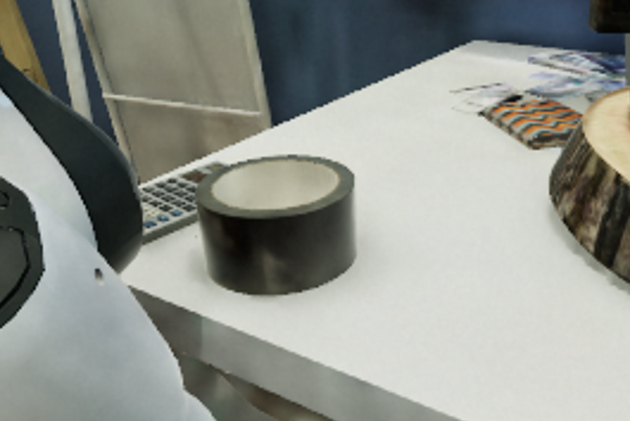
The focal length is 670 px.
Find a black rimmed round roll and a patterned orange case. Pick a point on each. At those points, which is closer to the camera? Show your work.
Black rimmed round roll: pixel (246, 224), depth ≈ 37.2 cm
Patterned orange case: pixel (524, 127), depth ≈ 62.5 cm
Compare the depths: 37.2 < 62.5
Closer to the camera: black rimmed round roll
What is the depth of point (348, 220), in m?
0.405
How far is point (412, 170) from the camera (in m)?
0.566
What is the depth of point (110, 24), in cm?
123.7
